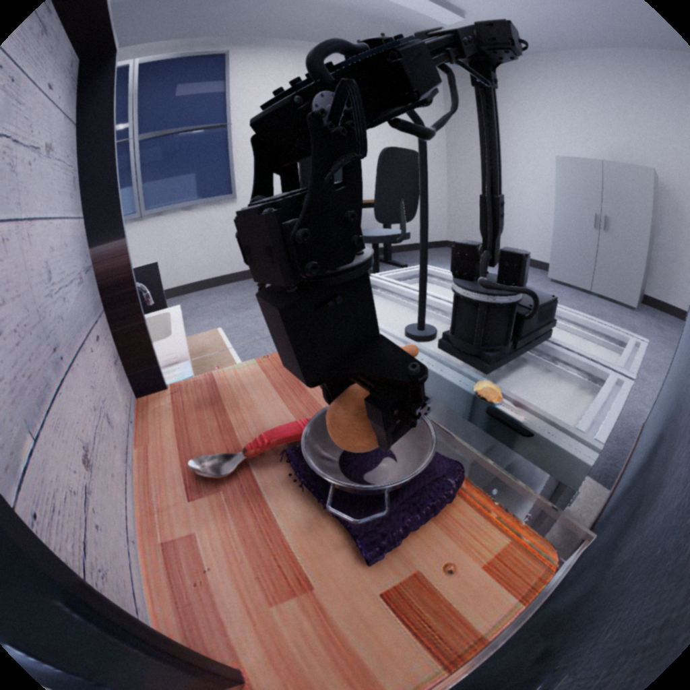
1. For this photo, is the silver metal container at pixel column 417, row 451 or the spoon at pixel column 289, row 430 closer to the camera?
the silver metal container
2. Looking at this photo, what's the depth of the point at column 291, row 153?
around 11.5 centimetres
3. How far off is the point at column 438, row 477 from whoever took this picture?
around 20.8 centimetres
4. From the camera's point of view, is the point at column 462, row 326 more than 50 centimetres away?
no
